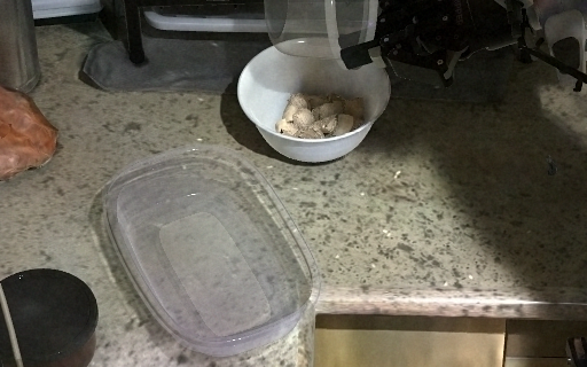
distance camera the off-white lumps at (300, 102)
2.01 m
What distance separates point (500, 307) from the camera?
1.86 m
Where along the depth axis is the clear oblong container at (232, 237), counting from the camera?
1.92 m
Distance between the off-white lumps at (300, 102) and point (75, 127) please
0.23 m
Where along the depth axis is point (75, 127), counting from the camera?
2.03 m
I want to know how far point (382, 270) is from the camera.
1.89 m
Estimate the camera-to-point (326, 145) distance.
1.93 m
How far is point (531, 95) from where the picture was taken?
2.05 m
